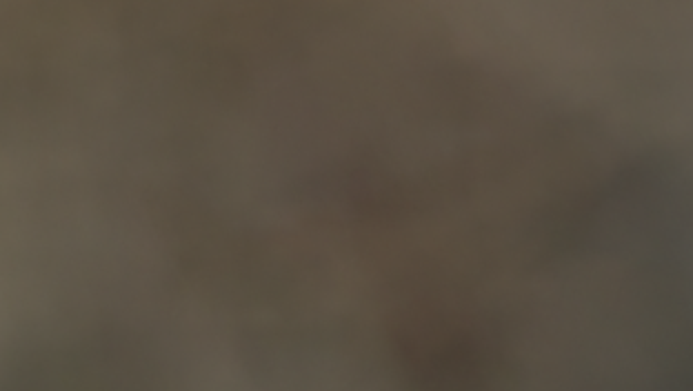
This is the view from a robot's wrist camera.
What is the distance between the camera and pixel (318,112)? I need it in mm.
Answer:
approximately 98 mm
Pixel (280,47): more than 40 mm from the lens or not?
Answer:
yes
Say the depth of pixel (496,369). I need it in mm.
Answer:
approximately 90 mm
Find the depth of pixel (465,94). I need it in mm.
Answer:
approximately 99 mm
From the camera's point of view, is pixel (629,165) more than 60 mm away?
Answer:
yes
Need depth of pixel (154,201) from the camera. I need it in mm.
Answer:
approximately 94 mm
